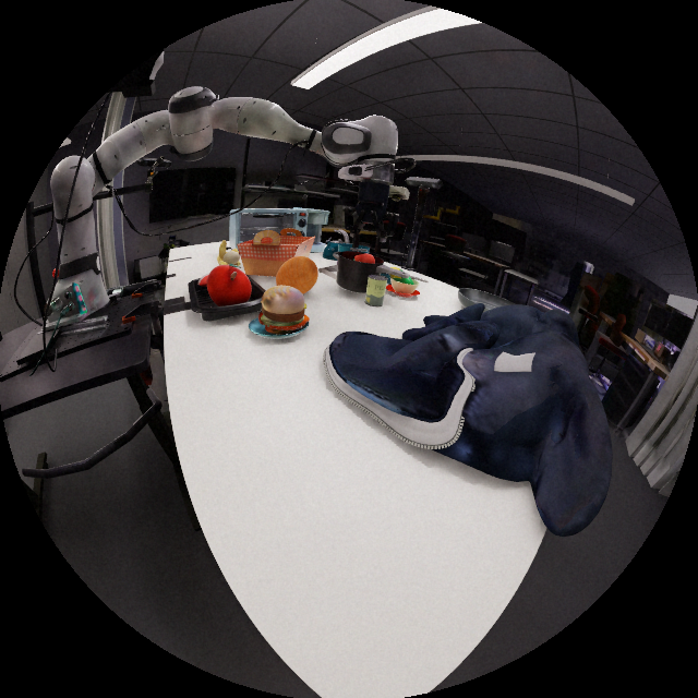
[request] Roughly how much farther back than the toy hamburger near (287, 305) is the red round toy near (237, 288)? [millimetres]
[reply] 50 mm
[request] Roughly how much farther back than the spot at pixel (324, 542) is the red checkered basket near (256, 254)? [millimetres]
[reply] 477 mm
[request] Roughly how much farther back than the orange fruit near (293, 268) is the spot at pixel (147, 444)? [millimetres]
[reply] 372 mm
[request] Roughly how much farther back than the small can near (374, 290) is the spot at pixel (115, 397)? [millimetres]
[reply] 497 mm
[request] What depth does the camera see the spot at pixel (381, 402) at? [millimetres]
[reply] 229 mm
